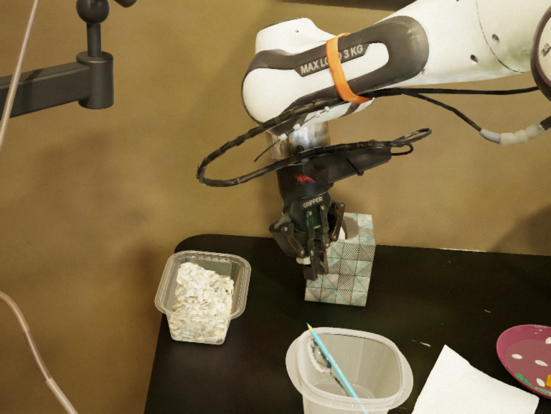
| 3D distance between the purple plate at (510,341) and the surface at (309,295) | 1.2 ft |
| direct distance the blue coloured pencil at (350,390)–the surface at (314,332) | 0.3 ft |
| the purple plate at (510,341) or the surface at (115,203) farther away | The surface at (115,203) |
| the surface at (43,199) to the surface at (115,203) dist | 0.5 ft |
| nearest pick (the blue coloured pencil at (350,390), the surface at (34,289)) | The blue coloured pencil at (350,390) |
| the surface at (534,168) range from camera | 4.5 ft |
| the surface at (43,199) depth | 4.6 ft |
